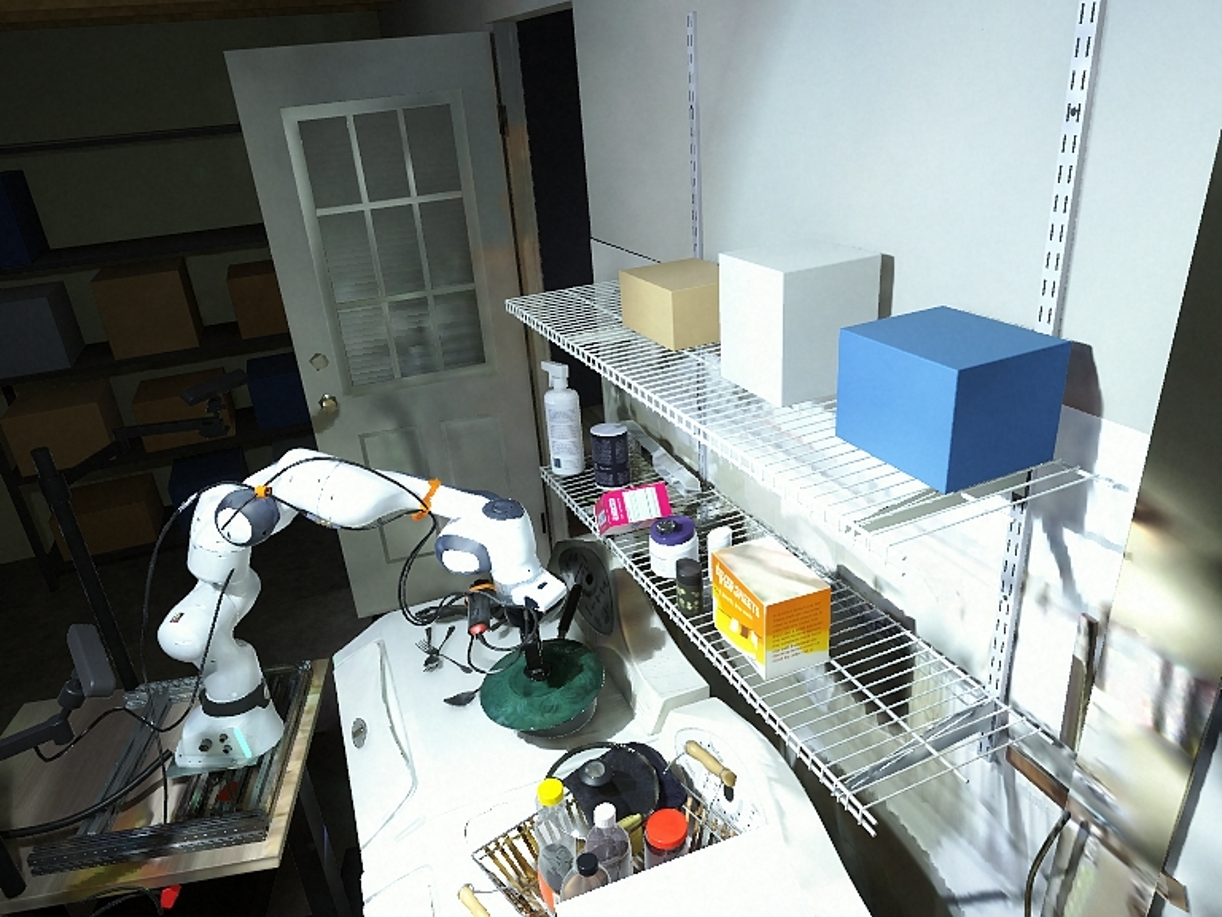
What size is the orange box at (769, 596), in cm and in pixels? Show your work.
Real size ≈ 22.2 cm
Endpoints: (755, 539), (789, 673)
Size in pixels = √((789 - 755)² + (673 - 539)²) = 138 px
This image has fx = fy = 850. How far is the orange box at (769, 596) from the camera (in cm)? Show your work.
Distance from the camera = focal length · real size / size in pixels = 850 · 22.2 / 138 = 136.7 cm
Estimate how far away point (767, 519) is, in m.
1.743
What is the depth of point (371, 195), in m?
2.740
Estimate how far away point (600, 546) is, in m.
1.973
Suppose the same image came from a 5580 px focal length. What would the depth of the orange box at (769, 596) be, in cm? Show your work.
Distance from the camera = focal length · real size / size in pixels = 5580 · 22.2 / 138 = 897.7 cm
